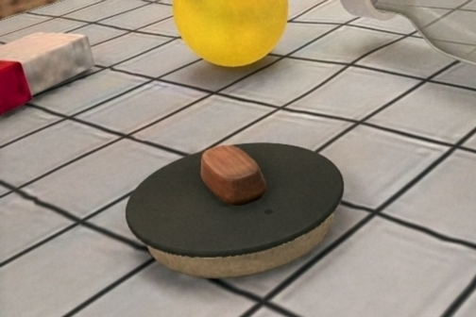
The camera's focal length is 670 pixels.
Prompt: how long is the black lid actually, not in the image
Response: 5.6 centimeters

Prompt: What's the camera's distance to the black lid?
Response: 17.2 centimeters

